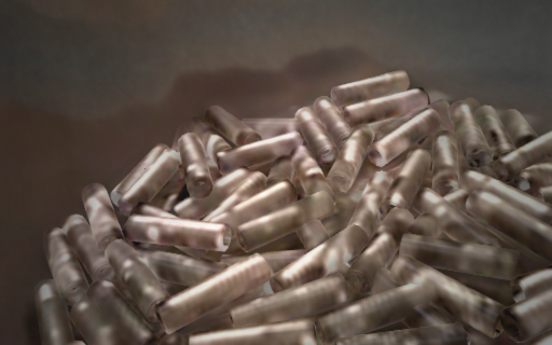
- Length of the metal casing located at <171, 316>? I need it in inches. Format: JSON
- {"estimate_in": 1.3}
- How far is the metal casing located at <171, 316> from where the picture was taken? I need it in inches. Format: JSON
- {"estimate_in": 6.4}
